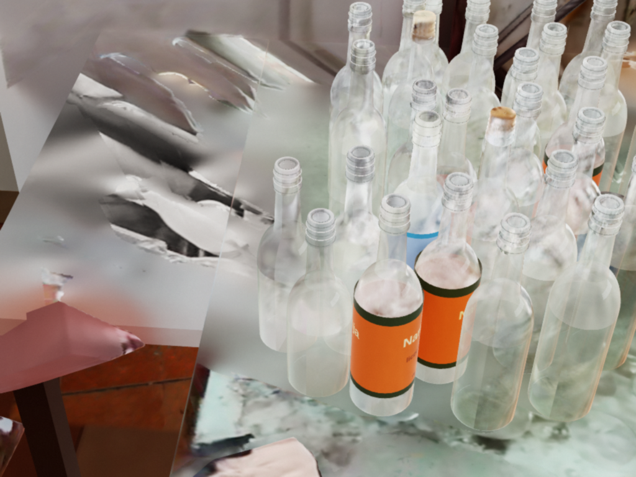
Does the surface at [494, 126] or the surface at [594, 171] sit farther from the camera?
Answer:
surface at [594, 171]
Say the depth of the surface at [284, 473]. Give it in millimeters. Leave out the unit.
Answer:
993
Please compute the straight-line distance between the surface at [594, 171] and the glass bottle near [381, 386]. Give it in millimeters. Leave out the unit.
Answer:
372
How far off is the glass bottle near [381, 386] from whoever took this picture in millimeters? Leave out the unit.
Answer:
1026
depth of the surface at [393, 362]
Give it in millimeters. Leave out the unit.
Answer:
1003
